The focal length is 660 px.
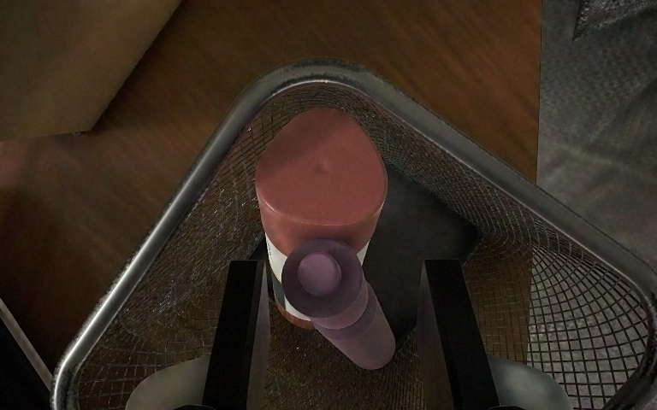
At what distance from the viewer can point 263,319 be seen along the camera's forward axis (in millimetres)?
124

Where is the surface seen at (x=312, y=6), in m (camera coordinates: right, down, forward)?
(-0.005, -0.067, 0.225)

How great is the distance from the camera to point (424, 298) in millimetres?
126

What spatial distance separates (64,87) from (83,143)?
0.05m

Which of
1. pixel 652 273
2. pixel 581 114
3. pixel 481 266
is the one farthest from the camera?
pixel 581 114

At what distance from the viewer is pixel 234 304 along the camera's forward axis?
0.383 feet

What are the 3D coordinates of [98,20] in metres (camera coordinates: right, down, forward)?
(-0.062, -0.049, 0.178)

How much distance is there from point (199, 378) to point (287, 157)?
4.8cm

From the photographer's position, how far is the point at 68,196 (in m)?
0.24

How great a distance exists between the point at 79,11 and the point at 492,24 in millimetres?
132

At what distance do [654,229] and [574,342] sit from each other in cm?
14.2

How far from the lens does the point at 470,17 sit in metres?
0.22

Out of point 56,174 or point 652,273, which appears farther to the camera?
point 56,174

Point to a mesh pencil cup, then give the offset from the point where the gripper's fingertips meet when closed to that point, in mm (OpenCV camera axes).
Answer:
[393, 253], offset (19, -2, 98)

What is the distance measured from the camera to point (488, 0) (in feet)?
0.73

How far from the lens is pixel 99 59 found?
0.20m

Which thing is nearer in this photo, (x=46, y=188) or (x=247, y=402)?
(x=247, y=402)

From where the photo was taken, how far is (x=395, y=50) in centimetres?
22.6
